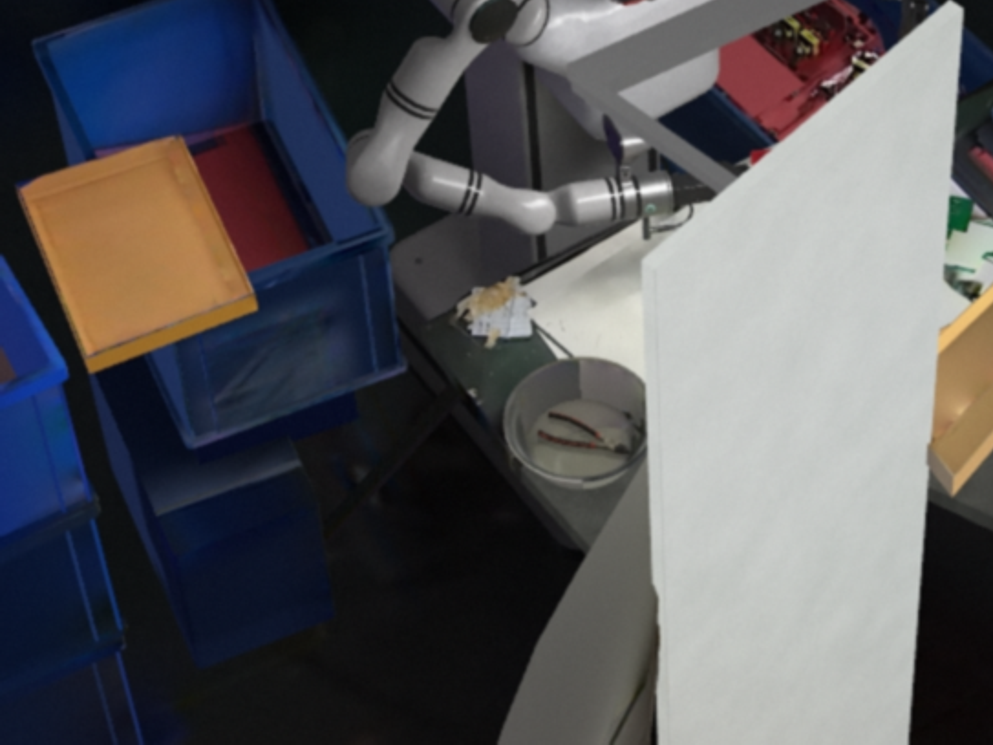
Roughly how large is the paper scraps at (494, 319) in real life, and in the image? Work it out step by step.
Real size ≈ 10.6 cm
Edges: (449, 319), (529, 319)
Apparent size = 529 − 449 = 80 px
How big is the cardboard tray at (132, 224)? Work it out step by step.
Real size ≈ 23.7 cm
Edges: (53, 280), (217, 214)
Apparent size = √((217 − 53)² + (280 − 214)²) = 177 px
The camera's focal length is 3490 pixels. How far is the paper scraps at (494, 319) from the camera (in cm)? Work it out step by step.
Depth = focal length × real size / apparent size = 3490 × 10.6 / 80 = 462.4 cm
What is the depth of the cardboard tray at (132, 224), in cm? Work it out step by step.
Depth = focal length × real size / apparent size = 3490 × 23.7 / 177 = 467.3 cm
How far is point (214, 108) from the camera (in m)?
5.143
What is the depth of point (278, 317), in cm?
473.3
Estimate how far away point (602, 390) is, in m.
4.521
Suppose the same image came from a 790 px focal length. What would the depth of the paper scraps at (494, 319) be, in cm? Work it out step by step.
Depth = focal length × real size / apparent size = 790 × 10.6 / 80 = 104.7 cm
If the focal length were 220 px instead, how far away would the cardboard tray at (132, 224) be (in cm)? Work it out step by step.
Depth = focal length × real size / apparent size = 220 × 23.7 / 177 = 29.5 cm
